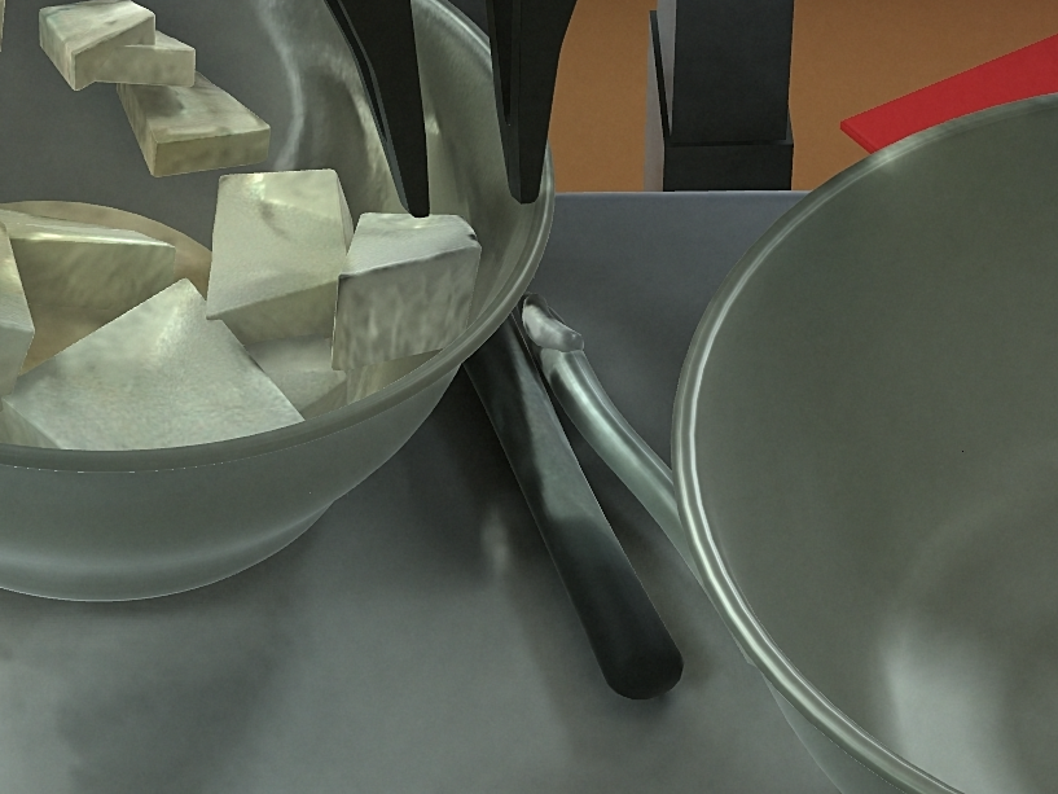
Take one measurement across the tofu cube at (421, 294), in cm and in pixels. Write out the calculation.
Actual span ≈ 2.6 cm
Opposite edges: (336, 287), (471, 299)
Span in the image = √((471 - 336)² + (299 - 287)²) = 136 px
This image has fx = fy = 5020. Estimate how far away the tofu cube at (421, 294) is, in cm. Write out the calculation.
Depth = focal length · actual span / span in the image = 5020 · 2.6 / 136 = 96.0 cm
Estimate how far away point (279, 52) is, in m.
1.037
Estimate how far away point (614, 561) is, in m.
0.985
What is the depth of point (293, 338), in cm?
98.2
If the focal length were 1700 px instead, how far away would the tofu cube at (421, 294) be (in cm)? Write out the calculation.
Depth = focal length · actual span / span in the image = 1700 · 2.6 / 136 = 32.5 cm
